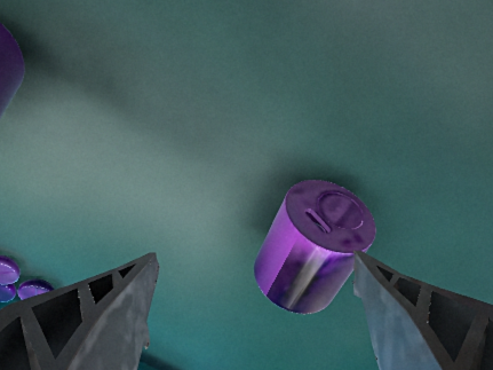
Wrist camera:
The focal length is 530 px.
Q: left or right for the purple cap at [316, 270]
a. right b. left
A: a
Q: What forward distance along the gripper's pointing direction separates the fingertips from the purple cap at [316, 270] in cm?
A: 1.9 cm
